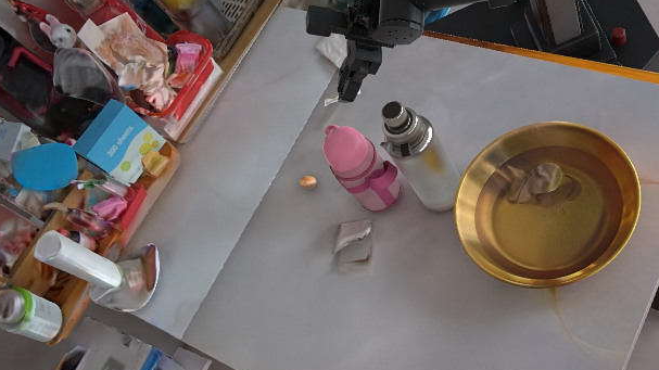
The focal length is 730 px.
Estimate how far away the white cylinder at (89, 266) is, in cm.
147.6
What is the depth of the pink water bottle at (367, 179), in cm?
131.4
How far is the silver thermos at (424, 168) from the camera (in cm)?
128.1
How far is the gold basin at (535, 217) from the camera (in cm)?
122.5
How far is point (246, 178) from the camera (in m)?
1.574
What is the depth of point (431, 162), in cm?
124.0
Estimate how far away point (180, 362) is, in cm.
154.0
